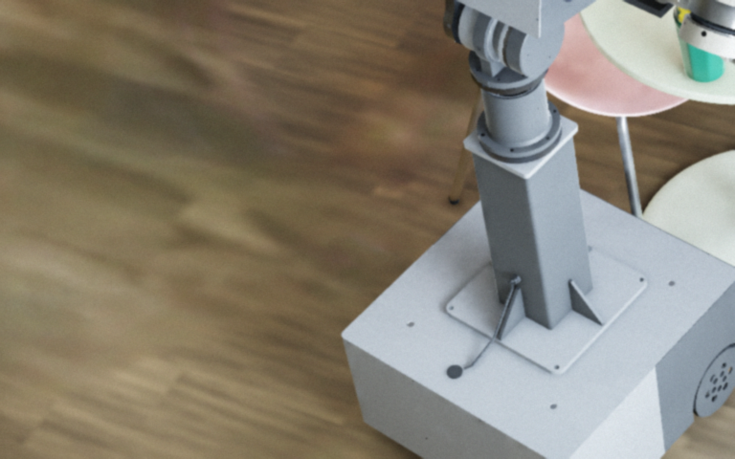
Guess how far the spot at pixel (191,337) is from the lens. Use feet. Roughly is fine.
15 ft.
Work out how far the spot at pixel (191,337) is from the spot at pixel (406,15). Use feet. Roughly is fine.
3 ft.
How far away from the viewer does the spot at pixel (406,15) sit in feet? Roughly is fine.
17 ft.
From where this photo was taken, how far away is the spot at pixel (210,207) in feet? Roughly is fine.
16 ft.
